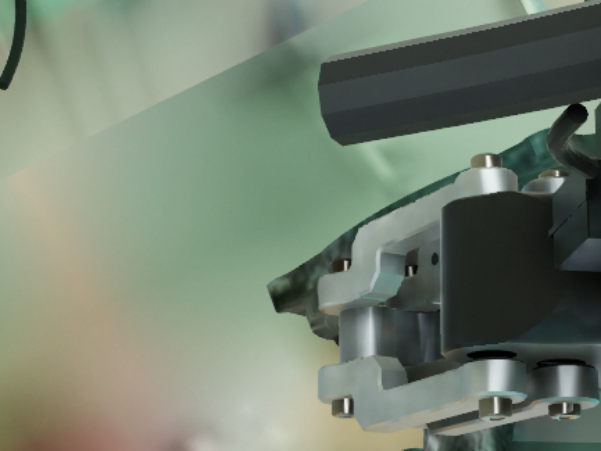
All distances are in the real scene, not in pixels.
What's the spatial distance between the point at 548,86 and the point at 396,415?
10.6 cm.
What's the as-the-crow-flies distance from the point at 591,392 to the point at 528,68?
9.2 cm.
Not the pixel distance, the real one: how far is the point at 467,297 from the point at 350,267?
4.4 cm.
